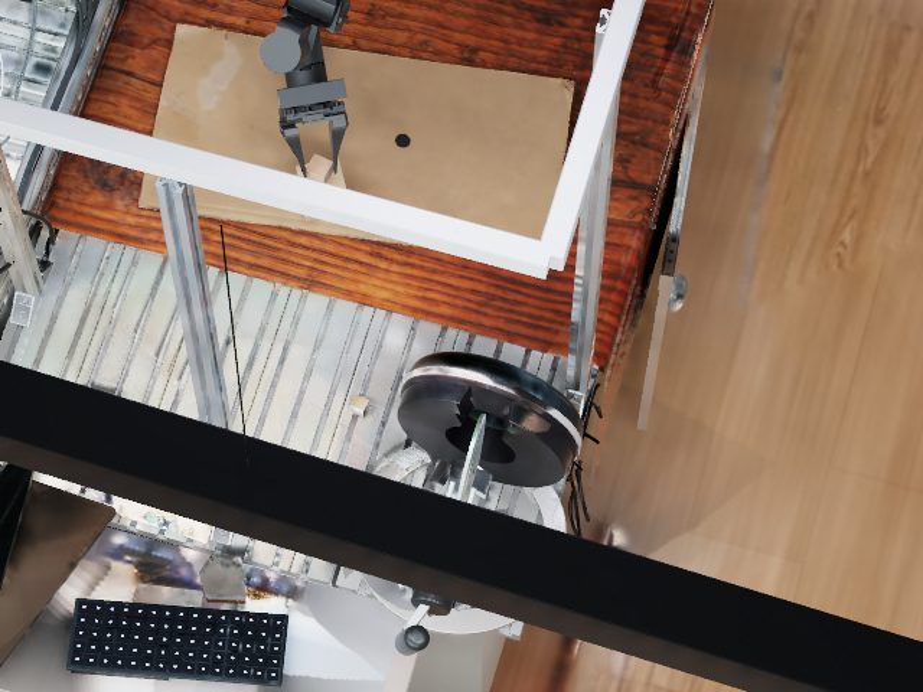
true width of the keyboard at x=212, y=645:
0.10 metres
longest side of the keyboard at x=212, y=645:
0.28 metres
